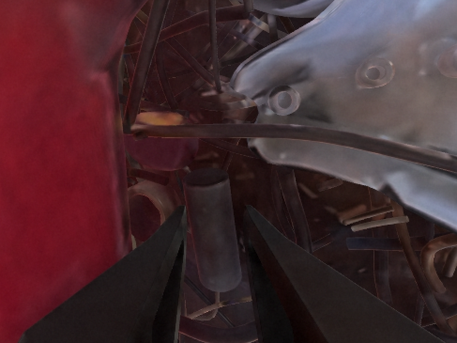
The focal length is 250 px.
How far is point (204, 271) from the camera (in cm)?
12.4
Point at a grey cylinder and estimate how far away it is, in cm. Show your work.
Position in the image: (209, 199)
Opposite edges: (203, 168), (224, 292)
Apparent size = √((224 − 203)² + (292 − 168)²) = 126 px
Real size ≈ 6.1 cm
Distance = focal length × real size / apparent size = 250 × 6.1 / 126 = 12.1 cm
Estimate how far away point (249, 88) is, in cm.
8.1
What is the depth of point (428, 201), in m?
0.065
